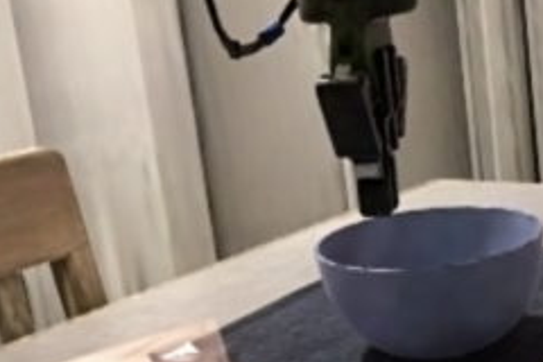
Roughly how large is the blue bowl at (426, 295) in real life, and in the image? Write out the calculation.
Physical size ≈ 13.2 cm
Edges: (328, 294), (540, 273)
Size in pixels = sqrt((540 - 328)^2 + (294 - 273)^2) = 213 px
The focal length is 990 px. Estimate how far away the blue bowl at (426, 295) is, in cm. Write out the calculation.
Depth = focal length * physical size / size in pixels = 990 * 13.2 / 213 = 61.4 cm
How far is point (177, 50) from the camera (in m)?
2.383
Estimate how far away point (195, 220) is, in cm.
244.5
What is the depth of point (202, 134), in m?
2.478
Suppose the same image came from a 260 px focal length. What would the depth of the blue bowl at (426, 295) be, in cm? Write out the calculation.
Depth = focal length * physical size / size in pixels = 260 * 13.2 / 213 = 16.1 cm
